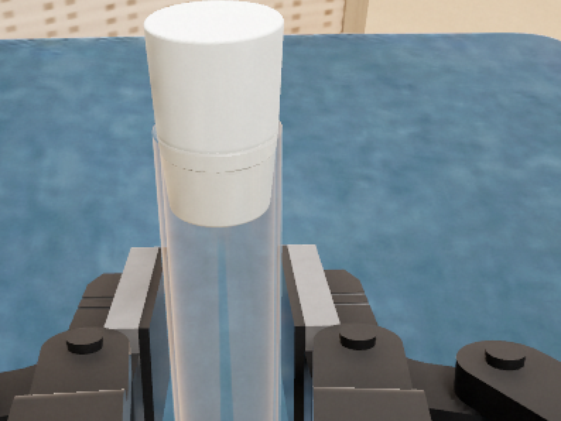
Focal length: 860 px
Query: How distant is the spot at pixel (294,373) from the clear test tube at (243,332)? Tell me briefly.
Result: They're about 18 mm apart.
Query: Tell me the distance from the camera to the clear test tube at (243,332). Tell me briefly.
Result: It's about 140 mm away.
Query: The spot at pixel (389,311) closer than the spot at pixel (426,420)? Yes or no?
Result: No.
